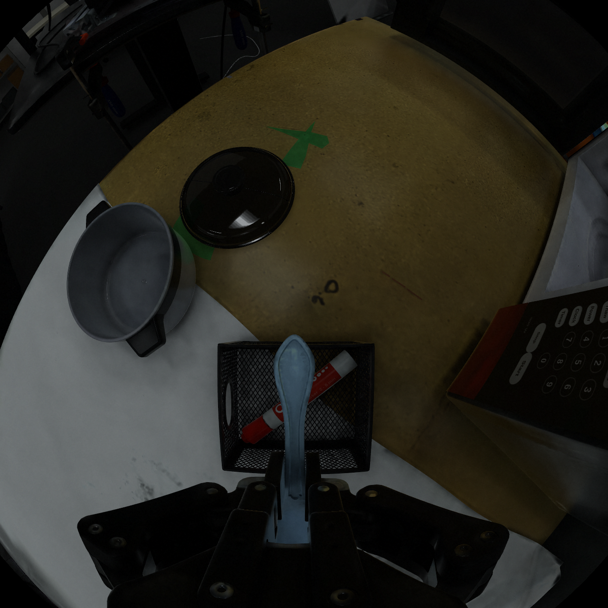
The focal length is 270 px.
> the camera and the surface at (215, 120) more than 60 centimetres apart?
Nope.
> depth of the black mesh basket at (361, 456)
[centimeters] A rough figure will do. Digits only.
19
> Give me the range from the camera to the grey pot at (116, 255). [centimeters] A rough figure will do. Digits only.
25
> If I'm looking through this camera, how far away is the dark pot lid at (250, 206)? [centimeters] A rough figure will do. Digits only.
24
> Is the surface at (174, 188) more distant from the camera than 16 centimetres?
Yep.
